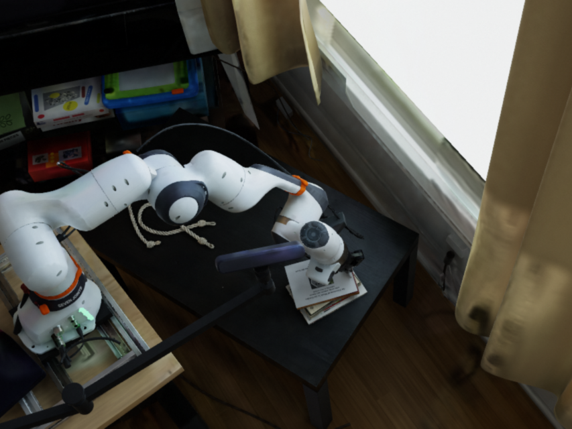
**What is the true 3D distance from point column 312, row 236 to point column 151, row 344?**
0.48 meters

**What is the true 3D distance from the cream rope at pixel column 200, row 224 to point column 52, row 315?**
0.67 meters

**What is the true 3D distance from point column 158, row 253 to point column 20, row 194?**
0.75 meters

